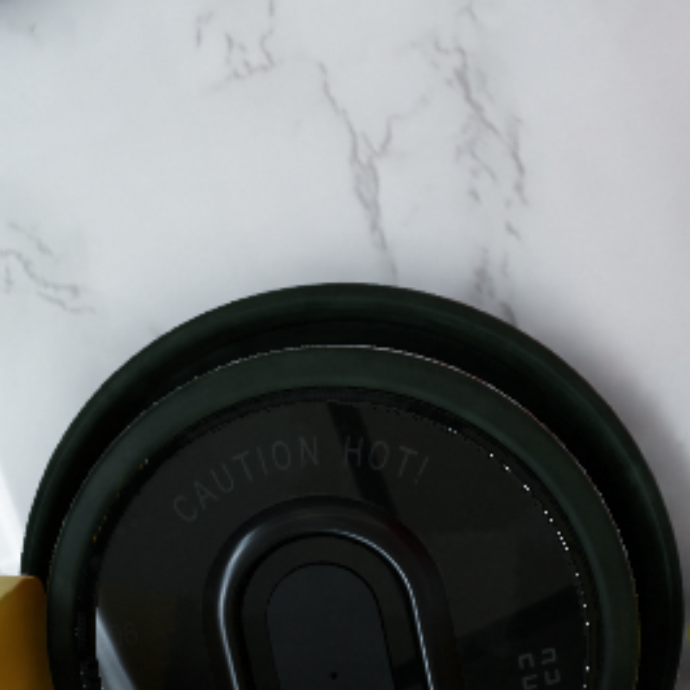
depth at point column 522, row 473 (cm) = 8.9
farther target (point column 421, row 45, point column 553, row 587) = point column 421, row 45
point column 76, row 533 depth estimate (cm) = 9.2
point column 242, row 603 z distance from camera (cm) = 9.1
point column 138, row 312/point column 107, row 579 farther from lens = point column 138, row 312
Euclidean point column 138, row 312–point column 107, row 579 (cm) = 5.0
